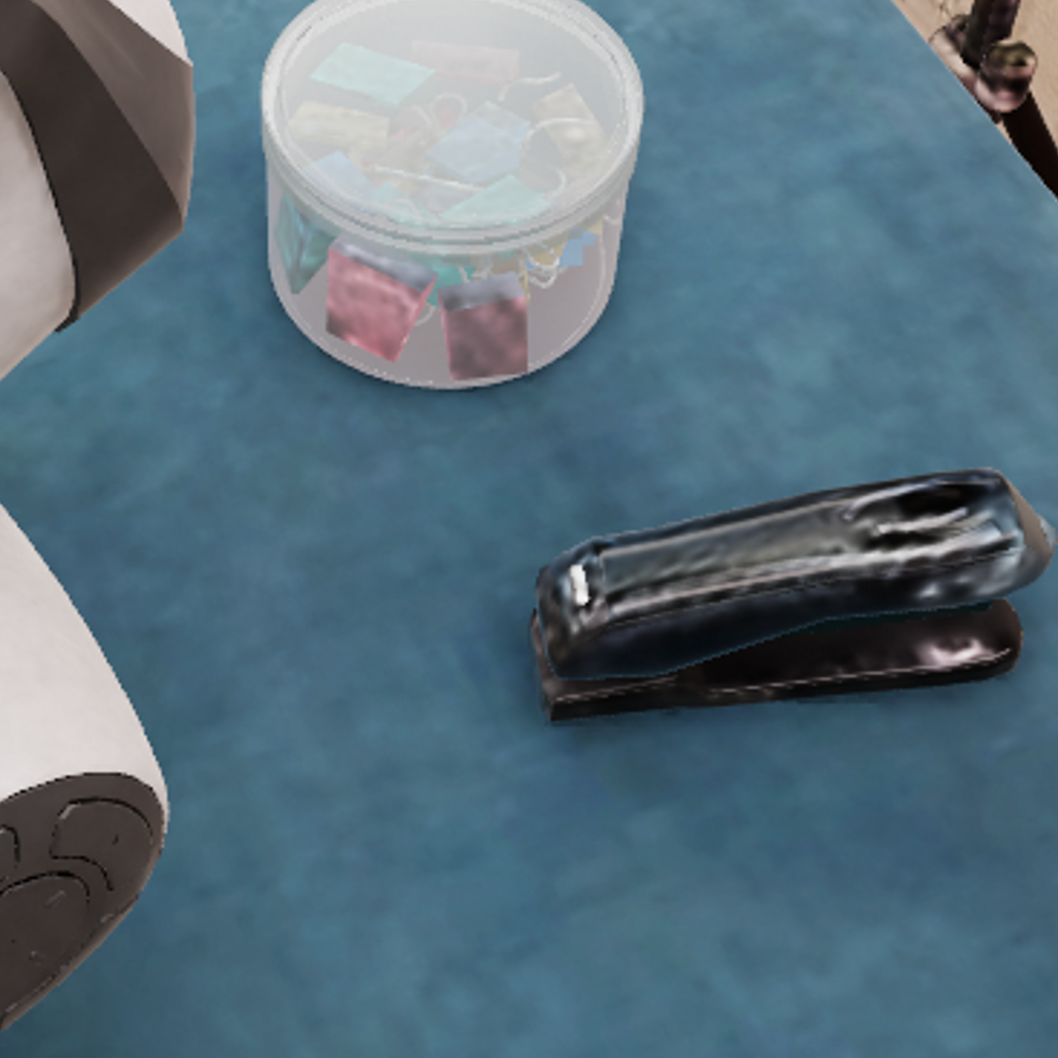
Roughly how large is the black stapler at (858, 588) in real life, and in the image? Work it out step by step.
Actual span: about 12.1 cm
Opposite edges: (528, 625), (1048, 567)
Span in the image = sqrt((1048 - 528)^2 + (625 - 567)^2) = 523 px
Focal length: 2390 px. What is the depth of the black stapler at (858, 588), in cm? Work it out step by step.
Distance = focal length * actual span / span in the image = 2390 * 12.1 / 523 = 55.3 cm
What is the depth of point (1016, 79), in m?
1.102
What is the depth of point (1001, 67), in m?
1.101
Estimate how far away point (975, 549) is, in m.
0.547
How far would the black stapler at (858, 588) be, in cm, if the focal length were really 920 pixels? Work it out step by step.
Distance = focal length * actual span / span in the image = 920 * 12.1 / 523 = 21.3 cm
